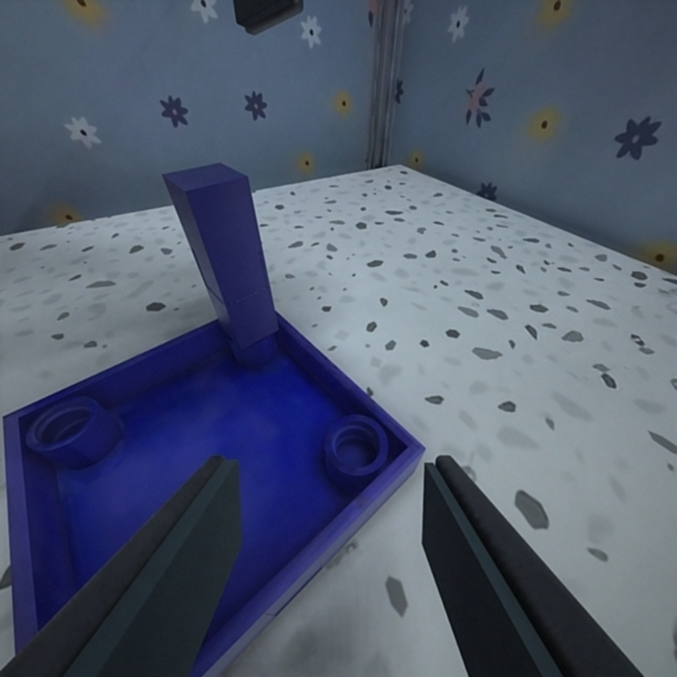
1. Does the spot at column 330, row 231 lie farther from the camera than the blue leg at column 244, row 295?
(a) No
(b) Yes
b
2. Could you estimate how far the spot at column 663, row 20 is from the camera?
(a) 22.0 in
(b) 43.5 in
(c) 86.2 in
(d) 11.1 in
d
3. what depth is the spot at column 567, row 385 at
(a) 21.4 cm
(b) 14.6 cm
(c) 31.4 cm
a
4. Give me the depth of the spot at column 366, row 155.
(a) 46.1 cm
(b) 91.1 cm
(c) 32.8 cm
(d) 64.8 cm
d
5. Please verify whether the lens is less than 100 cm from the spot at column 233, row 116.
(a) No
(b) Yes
b
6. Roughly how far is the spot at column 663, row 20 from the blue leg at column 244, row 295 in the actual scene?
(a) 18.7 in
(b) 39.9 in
a
